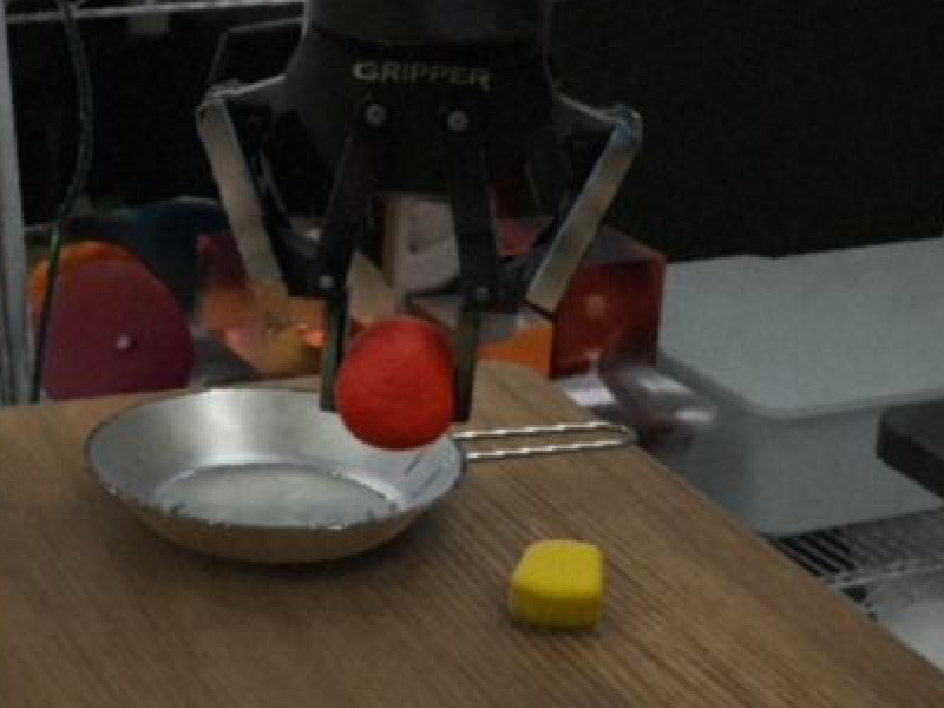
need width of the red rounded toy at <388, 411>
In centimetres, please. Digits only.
3.6
